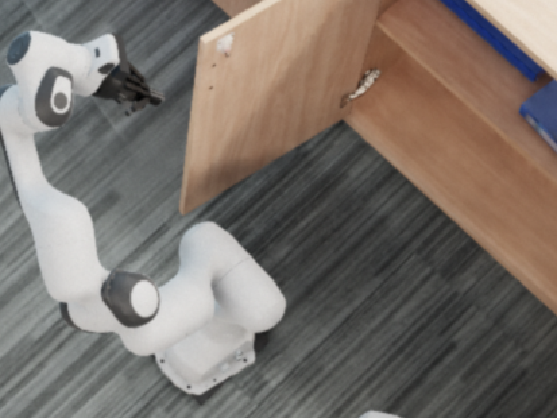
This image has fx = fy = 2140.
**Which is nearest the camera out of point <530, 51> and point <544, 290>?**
point <530, 51>

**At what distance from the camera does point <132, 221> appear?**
4.65 m

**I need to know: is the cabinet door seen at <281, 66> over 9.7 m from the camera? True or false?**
false

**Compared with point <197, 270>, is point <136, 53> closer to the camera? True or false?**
false

